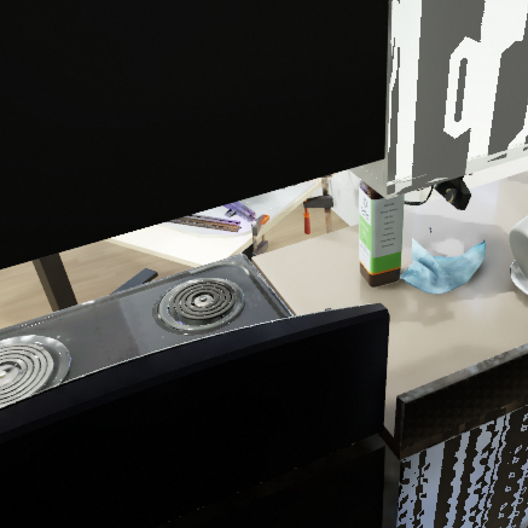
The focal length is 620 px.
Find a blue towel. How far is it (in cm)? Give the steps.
Location: (421, 274)
Edge pixels: (408, 265), (479, 266)
Span in pixels = sqrt((479 - 408)^2 + (266 - 265)^2) = 71 px
Actual span ≈ 15.0 cm
Depth = focal length * actual span / span in pixels = 620 * 15.0 / 71 = 131.0 cm
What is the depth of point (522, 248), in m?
1.225
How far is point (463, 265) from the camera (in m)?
1.345
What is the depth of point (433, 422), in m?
1.000
